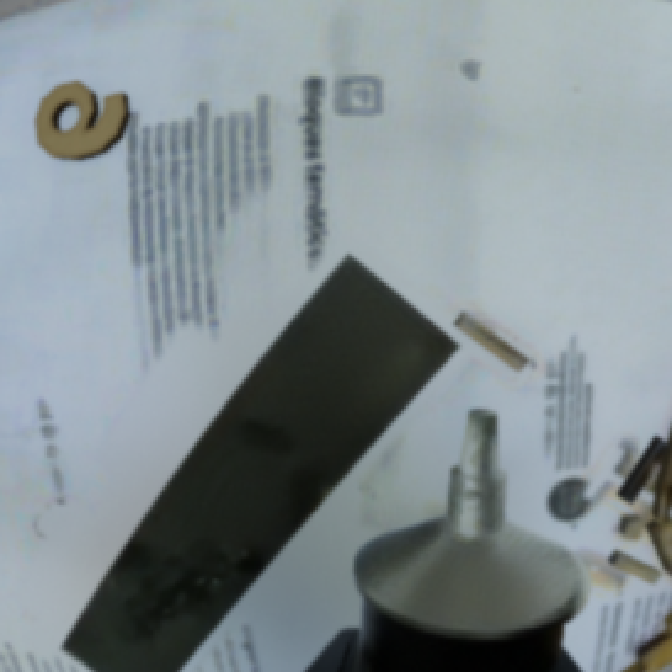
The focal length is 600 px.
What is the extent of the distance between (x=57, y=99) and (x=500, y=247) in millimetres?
80

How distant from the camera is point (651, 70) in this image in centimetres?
9.3

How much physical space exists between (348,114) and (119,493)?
0.076m

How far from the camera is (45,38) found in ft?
0.300

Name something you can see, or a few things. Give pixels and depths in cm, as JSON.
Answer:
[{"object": "dark grey rectangular plate", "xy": [244, 486], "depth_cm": 10.1}]

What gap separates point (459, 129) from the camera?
0.095 meters

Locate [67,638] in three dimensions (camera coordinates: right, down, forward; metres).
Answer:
(-0.058, 0.059, 0.105)

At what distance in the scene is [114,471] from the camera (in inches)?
3.98

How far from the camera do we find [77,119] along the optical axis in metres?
0.094

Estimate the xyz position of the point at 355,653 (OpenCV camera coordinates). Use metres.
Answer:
(0.002, 0.046, 0.079)

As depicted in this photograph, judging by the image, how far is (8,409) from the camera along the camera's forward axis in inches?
3.92

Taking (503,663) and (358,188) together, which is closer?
(503,663)

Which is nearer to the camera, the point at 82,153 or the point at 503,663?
the point at 503,663

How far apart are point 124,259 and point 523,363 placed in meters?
0.069

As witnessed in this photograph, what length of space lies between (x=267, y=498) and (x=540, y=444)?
0.164 feet

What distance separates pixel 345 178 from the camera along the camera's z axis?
0.096m

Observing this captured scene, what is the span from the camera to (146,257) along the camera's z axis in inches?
3.81

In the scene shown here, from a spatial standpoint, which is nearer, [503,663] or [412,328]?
[503,663]
